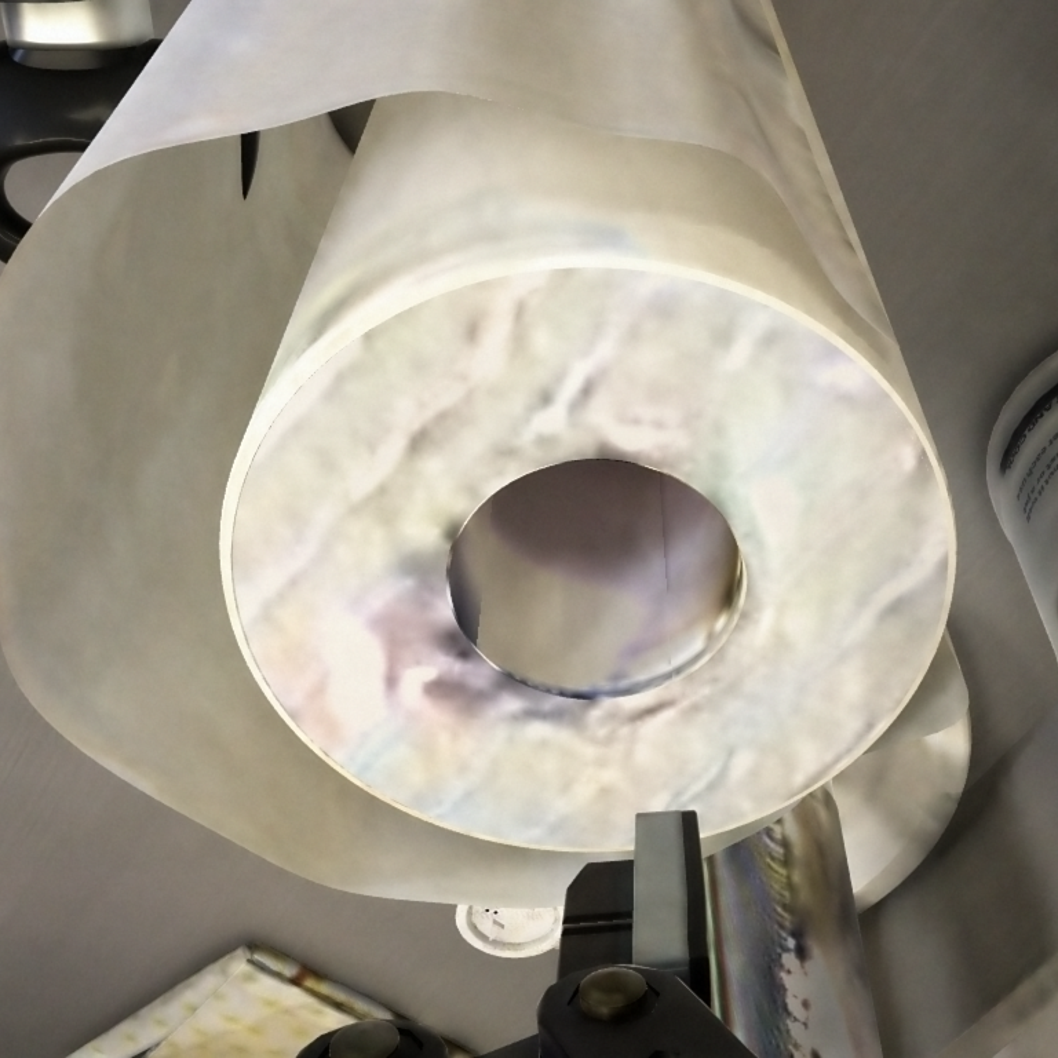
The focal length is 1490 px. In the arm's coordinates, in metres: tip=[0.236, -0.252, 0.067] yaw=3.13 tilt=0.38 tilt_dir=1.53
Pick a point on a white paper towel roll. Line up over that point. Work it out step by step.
White paper towel roll: at (218, 486)
Going straight down, the gripper lands at: (877, 563)
Offset right in the image: about -0.119 m
Offset up in the image: about -0.032 m (measured parallel to the ground, though from here the point appears above the landing spot)
Image right, in the arm's axes = (cos(yaw), sin(yaw)) = (cos(3.13), sin(3.13)) = (-1.000, 0.012)
Image up, in the arm's axes = (-sin(yaw), cos(yaw)) = (-0.012, -1.000)
Move = offset right * image right + offset up * image up = -0.119 * (-1.000, 0.012) + (-0.032) * (-0.012, -1.000) = (0.119, 0.031) m
Target = tip + move = (0.236, -0.252) + (0.119, 0.031) = (0.355, -0.221) m
Distance to move = sqrt(0.119^2 + 0.031^2) = 0.123 m
Lined up before the move (within 0.02 m)? 0.123 >= 0.02, so no
